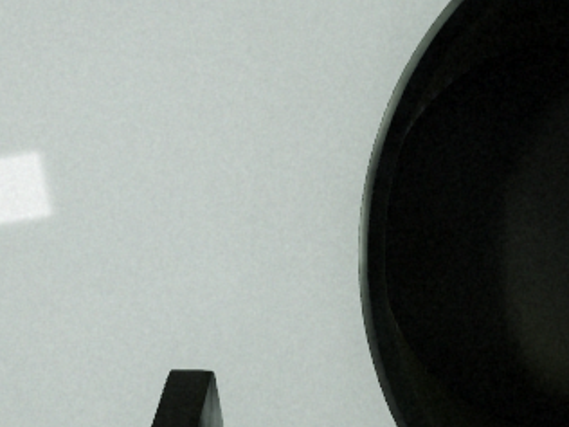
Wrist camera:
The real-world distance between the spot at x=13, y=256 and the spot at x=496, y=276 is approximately 17.2 cm.
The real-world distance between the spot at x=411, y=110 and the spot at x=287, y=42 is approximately 11.6 cm.
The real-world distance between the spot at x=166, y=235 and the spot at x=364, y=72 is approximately 9.2 cm.
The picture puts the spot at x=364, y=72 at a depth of 26.6 cm.
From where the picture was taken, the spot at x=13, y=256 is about 27.2 cm away.
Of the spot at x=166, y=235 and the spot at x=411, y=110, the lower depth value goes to the spot at x=411, y=110.
